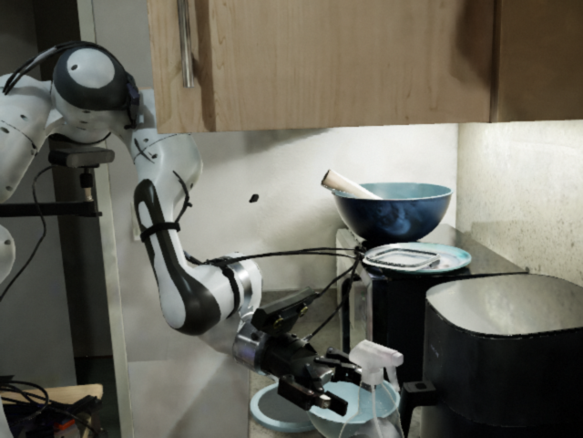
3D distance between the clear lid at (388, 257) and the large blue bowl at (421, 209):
0.143 m
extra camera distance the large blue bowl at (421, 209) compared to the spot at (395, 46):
0.577 m
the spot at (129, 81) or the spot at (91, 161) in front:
the spot at (129, 81)
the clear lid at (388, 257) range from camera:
1.161 m
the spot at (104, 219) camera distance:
1.487 m
